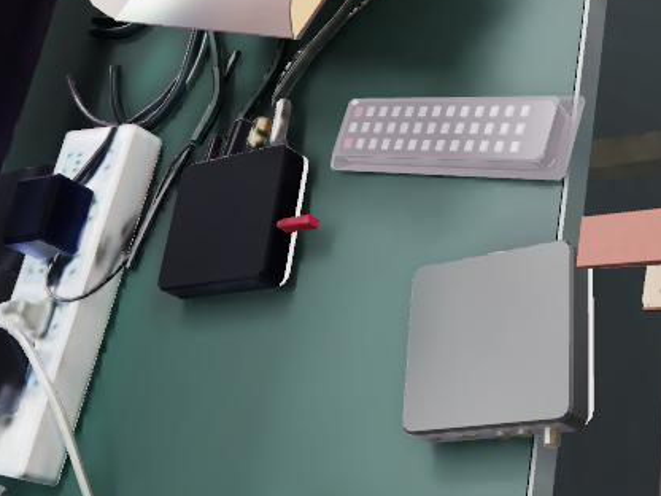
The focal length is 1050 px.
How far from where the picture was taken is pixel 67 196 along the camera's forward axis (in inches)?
32.53

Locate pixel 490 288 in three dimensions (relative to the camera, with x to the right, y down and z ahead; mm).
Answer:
(90, 23, 587)

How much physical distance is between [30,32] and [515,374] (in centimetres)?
56.9

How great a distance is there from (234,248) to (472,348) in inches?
8.73

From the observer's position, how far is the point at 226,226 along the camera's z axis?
75.2 cm

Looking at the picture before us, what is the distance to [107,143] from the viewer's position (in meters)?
0.873

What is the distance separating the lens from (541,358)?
55.0cm

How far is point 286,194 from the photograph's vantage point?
0.737 m

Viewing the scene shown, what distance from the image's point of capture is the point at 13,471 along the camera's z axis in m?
0.785

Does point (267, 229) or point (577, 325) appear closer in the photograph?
point (577, 325)

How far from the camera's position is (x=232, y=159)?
775 mm

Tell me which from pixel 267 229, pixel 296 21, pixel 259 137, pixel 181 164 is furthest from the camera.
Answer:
pixel 181 164

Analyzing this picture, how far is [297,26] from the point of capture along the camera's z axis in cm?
63.9

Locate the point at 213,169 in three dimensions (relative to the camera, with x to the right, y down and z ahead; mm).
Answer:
(-87, -58, 785)

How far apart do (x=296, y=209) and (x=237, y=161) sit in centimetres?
6.3

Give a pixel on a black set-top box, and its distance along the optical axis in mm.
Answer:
(261, 191), 742 mm

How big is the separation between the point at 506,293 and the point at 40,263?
0.439 m

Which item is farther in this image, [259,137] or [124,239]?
[124,239]
